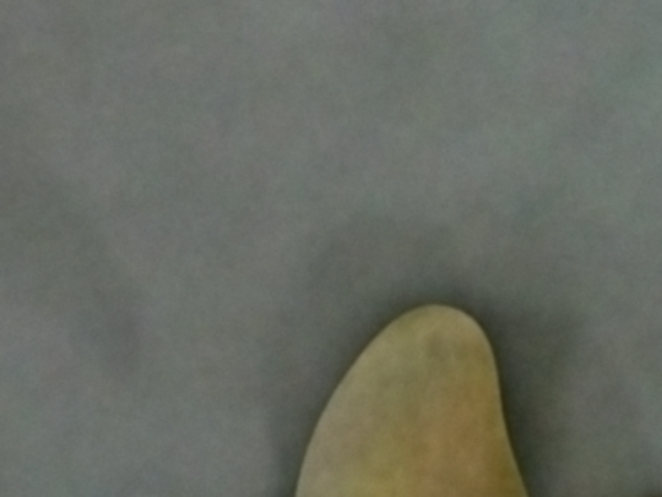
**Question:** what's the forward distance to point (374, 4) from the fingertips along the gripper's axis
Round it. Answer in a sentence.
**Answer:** The approach-axis offset between the TCP and point (374, 4) is 2 centimeters.

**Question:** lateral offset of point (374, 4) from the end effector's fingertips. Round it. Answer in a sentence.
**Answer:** The sideways correction needed to align the end effector with point (374, 4) is 1 centimeter to the left.

